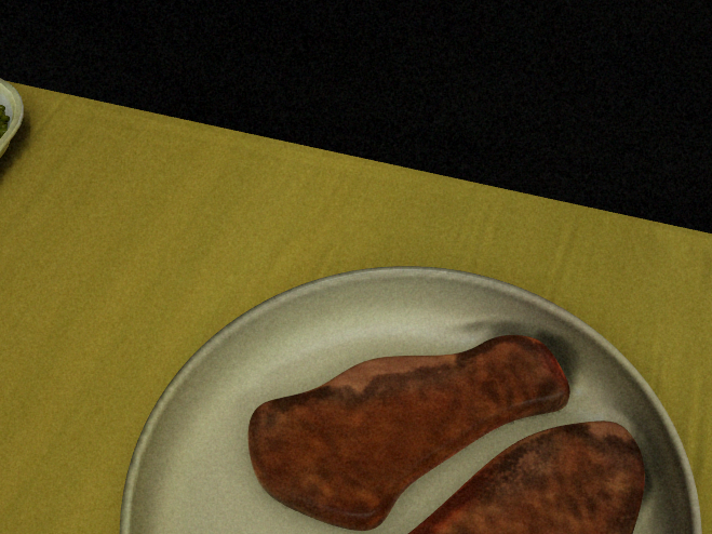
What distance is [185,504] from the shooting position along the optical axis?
373mm

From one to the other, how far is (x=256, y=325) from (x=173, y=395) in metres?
0.047

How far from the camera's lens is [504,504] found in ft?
1.181

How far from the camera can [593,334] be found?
1.272 feet

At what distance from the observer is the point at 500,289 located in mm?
407

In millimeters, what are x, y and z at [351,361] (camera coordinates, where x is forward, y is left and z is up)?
(416, 2, -41)

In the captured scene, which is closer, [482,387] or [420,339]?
[482,387]

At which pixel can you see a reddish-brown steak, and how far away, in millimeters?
(351, 469), 371 millimeters

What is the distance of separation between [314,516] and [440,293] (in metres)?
0.111

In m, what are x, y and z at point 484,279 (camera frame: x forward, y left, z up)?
(0.408, -0.055, -0.005)

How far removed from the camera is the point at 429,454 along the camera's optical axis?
1.226 ft

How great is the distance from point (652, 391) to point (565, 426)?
0.036 meters

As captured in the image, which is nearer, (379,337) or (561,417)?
(561,417)

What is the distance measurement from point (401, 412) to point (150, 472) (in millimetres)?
99

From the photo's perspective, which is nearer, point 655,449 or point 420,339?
point 655,449

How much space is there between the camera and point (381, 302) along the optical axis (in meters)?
0.421

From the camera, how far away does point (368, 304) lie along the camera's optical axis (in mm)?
421

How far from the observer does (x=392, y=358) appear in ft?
1.322
